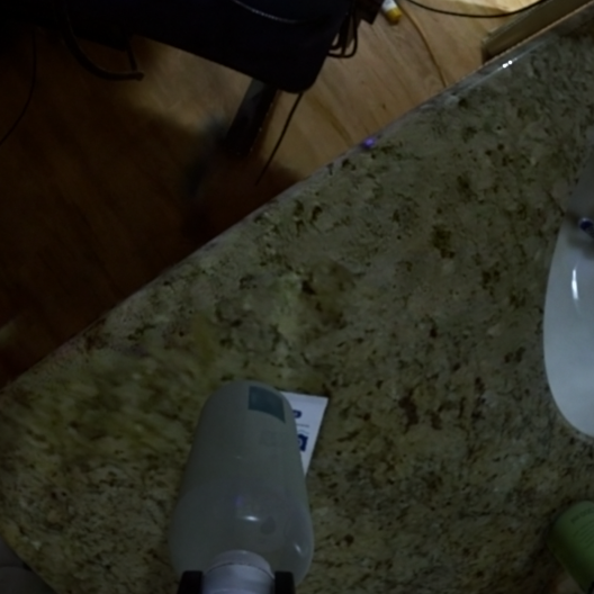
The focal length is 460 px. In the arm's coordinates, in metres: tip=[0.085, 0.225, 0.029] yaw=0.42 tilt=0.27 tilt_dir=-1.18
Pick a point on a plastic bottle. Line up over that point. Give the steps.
Plastic bottle: at (250, 424)
Going straight down, the gripper lands at: (241, 532)
Offset right in the picture ~ 0.004 m
Offset up in the picture ~ 0.030 m
Picture right, in the arm's axes = (cos(yaw), sin(yaw)) = (cos(0.42), sin(0.42)) = (0.913, 0.408)
Picture up, in the arm's axes = (-sin(yaw), cos(yaw)) = (-0.408, 0.913)
Move = offset right * picture right + offset up * picture up = 0.004 * (0.913, 0.408) + 0.030 * (-0.408, 0.913) = (-0.009, 0.029) m
Target = tip + move = (0.085, 0.225) + (-0.009, 0.029) = (0.076, 0.254) m
Length of the move = sqrt((-0.009)**2 + 0.029**2) = 0.030 m
Already lined up (within 0.02 m)? 0.030 >= 0.02, so no
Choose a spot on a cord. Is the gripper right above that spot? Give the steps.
Cord: at (275, 20)
Going straight down, the gripper lands at: (241, 532)
Offset right in the picture ~ 0.023 m
Offset up in the picture ~ 0.302 m
Picture right, in the arm's axes = (cos(yaw), sin(yaw)) = (cos(0.42), sin(0.42)) = (0.913, 0.408)
Picture up, in the arm's axes = (-sin(yaw), cos(yaw)) = (-0.408, 0.913)
Move = offset right * picture right + offset up * picture up = 0.023 * (0.913, 0.408) + 0.302 * (-0.408, 0.913) = (-0.102, 0.285) m
Target = tip + move = (0.085, 0.225) + (-0.102, 0.285) = (-0.017, 0.510) m
Length of the move = sqrt((-0.102)**2 + 0.285**2) = 0.303 m
Lined up (within 0.02 m)? 0.303 >= 0.02, so no
